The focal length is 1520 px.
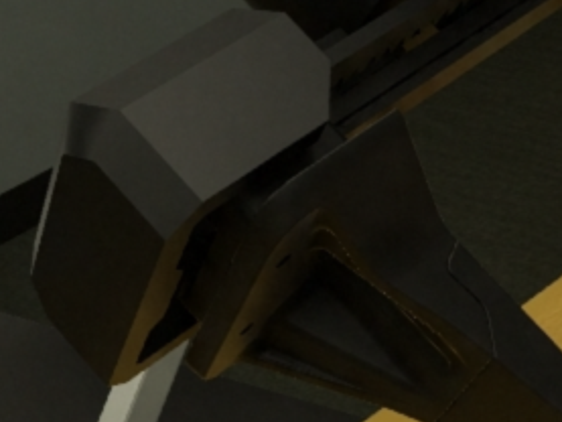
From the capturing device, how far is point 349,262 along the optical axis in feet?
0.780

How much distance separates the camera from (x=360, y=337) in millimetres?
257

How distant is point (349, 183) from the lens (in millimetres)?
227

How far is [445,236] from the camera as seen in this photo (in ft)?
0.790

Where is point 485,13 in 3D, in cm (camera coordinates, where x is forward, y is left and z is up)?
(28.2, -3.8, 3.6)

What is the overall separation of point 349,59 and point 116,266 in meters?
0.054

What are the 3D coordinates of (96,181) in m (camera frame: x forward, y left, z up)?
(0.221, 0.027, 0.004)

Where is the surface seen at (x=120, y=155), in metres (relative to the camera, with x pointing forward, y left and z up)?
(0.217, 0.023, 0.008)

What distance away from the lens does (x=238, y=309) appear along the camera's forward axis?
0.239 meters

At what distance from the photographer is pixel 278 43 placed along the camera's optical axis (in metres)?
0.231

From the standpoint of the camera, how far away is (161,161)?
215 millimetres

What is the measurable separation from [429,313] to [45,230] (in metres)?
0.062

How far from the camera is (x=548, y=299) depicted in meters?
0.772

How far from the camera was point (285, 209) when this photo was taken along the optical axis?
22.0cm
